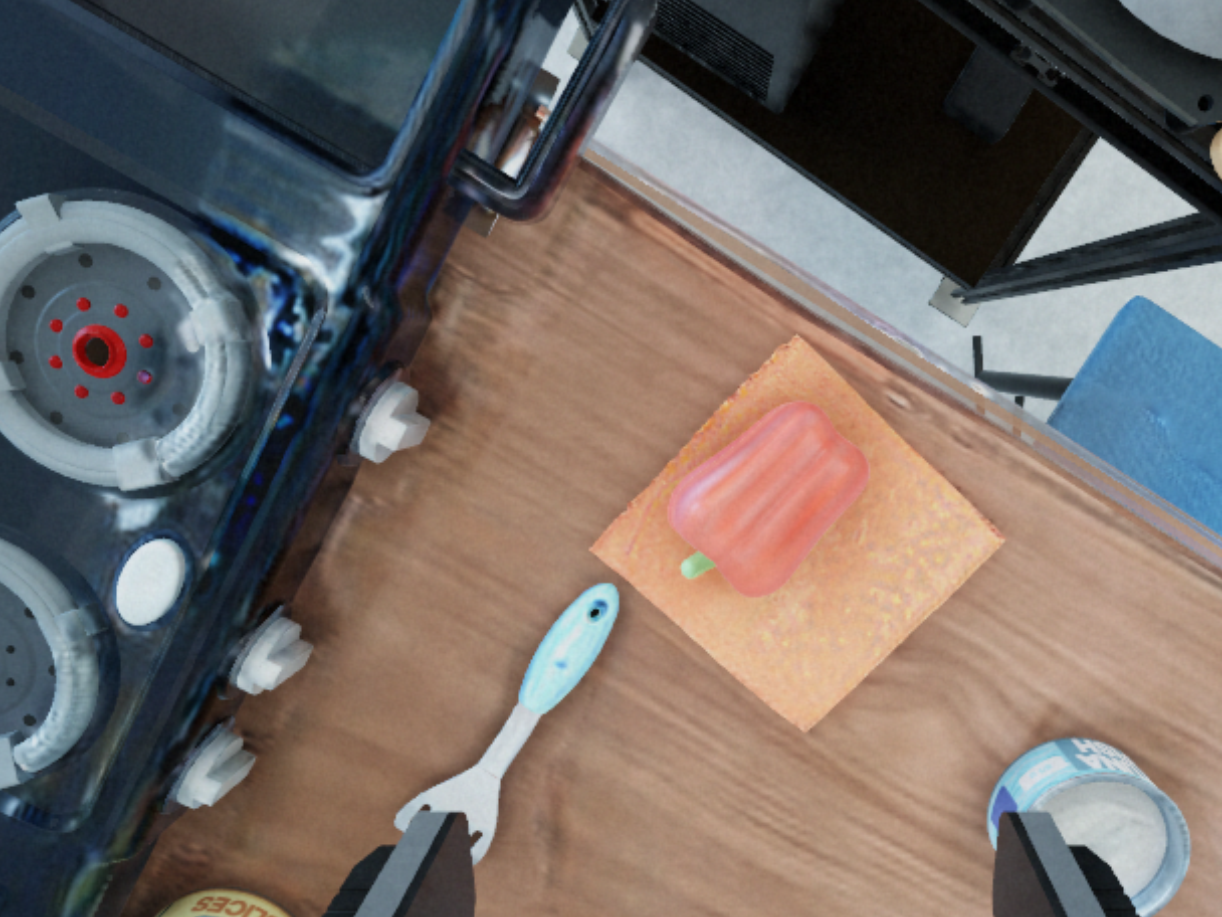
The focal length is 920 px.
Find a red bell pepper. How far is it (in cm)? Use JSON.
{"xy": [782, 503], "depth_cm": 28.9}
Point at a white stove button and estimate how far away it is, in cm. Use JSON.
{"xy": [139, 586], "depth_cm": 28.8}
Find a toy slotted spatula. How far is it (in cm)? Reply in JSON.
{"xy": [467, 791], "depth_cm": 34.0}
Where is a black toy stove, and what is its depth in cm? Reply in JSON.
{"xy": [169, 173], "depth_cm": 26.5}
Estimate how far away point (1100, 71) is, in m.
0.31
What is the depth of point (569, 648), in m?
0.33
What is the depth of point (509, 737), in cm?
33.4
